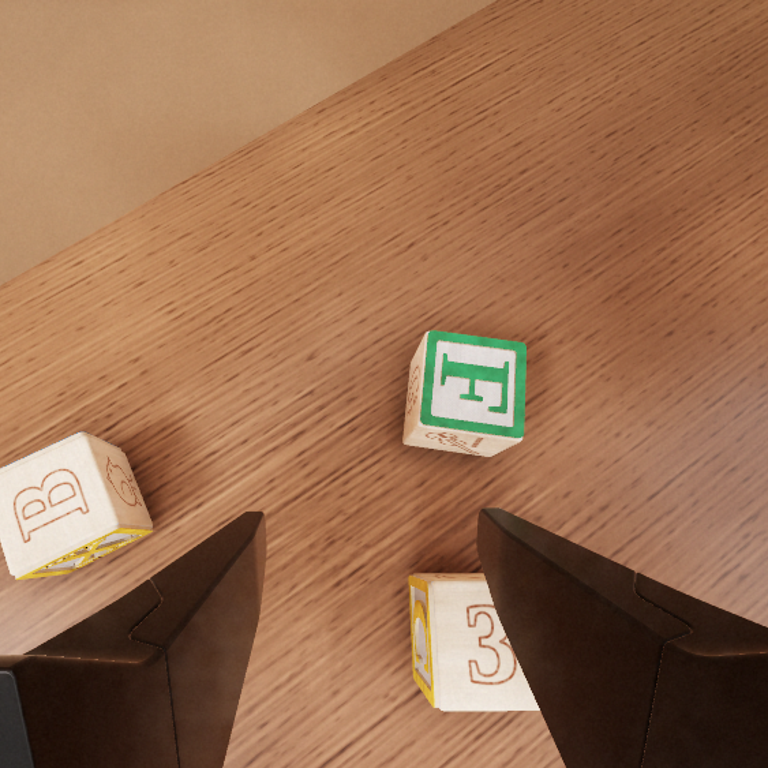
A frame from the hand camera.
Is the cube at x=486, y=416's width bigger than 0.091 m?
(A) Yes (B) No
B
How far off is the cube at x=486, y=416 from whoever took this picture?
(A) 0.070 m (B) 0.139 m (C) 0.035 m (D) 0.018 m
B
